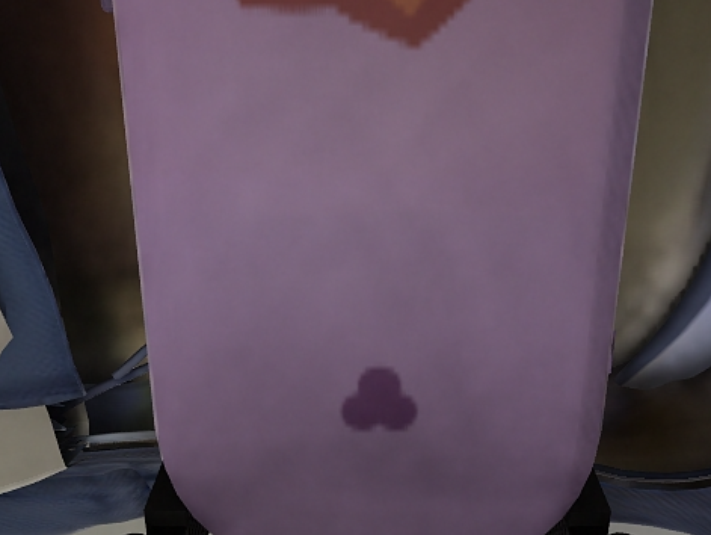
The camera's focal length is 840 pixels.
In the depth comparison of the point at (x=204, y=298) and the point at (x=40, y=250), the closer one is the point at (x=204, y=298).
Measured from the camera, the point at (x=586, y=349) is 13.6 centimeters away.
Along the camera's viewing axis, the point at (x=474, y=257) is 13.1 centimeters out.
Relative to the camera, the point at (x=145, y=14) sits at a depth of 11.8 centimeters.
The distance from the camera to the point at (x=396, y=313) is 13.4 centimeters.
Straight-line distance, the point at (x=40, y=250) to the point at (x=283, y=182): 8.6 centimeters.
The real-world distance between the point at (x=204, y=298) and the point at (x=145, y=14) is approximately 4.4 centimeters.
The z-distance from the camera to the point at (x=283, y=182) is 12.7 centimeters.
